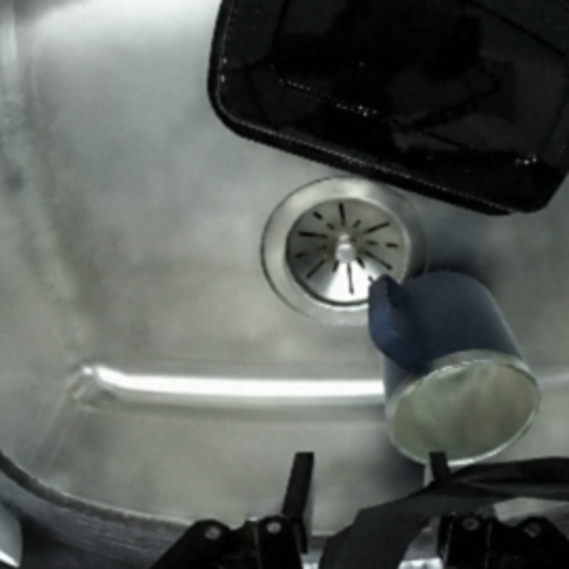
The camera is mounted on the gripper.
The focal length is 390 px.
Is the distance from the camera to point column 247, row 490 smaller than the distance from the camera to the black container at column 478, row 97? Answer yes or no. no
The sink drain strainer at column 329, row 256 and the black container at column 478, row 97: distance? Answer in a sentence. A straight line from the sink drain strainer at column 329, row 256 to the black container at column 478, row 97 would be 164 mm long.
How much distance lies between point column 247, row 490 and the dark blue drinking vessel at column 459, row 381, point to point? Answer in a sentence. The real-world distance between point column 247, row 490 and the dark blue drinking vessel at column 459, row 381 is approximately 175 mm.
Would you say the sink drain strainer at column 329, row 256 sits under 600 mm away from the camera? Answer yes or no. yes
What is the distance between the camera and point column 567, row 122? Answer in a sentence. From the viewpoint of this photo, point column 567, row 122 is 142 mm away.
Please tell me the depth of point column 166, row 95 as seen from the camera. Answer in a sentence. From where the picture was taken, point column 166, row 95 is about 218 mm away.
